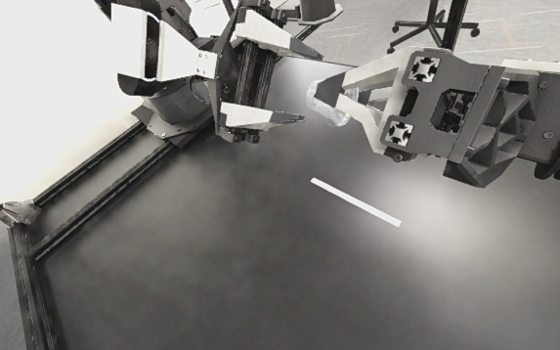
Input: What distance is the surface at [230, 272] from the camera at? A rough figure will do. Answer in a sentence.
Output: The depth at the surface at [230, 272] is 0.34 meters.
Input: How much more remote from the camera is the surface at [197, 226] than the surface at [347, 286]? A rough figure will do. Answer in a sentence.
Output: Along the optical axis, the surface at [197, 226] is offset behind the surface at [347, 286] by 0.12 meters.
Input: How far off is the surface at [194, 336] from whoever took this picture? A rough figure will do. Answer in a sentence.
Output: Seen from the camera, the surface at [194, 336] lies at a depth of 0.30 meters.
